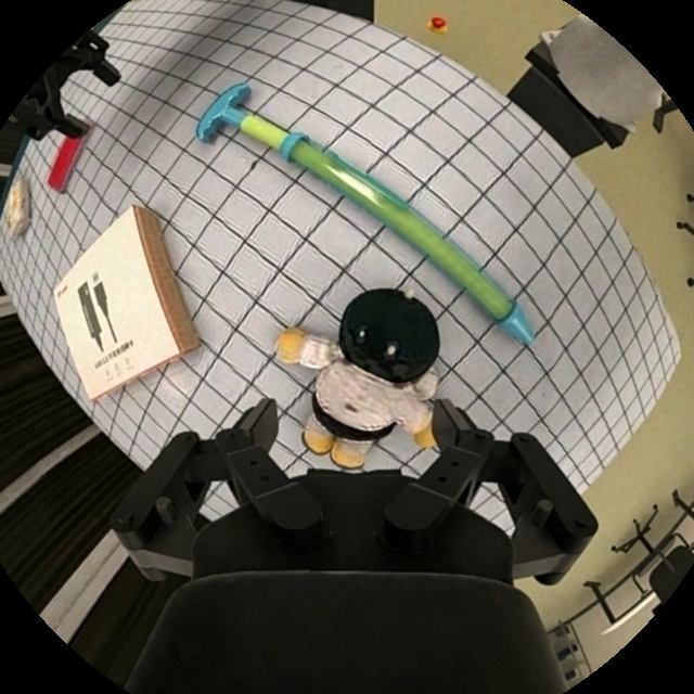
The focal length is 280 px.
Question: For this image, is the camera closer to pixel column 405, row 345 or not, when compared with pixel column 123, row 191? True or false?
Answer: True

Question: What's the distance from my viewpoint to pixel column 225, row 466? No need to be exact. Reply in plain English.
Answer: Pixel column 225, row 466 sits about 10 cm away.

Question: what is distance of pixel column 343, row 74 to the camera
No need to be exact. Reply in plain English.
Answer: Roughly 20 cm.

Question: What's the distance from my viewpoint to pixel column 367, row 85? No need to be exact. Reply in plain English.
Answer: 20 cm, roughly.

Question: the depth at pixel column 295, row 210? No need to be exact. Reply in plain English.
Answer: The camera is 24 cm from pixel column 295, row 210.

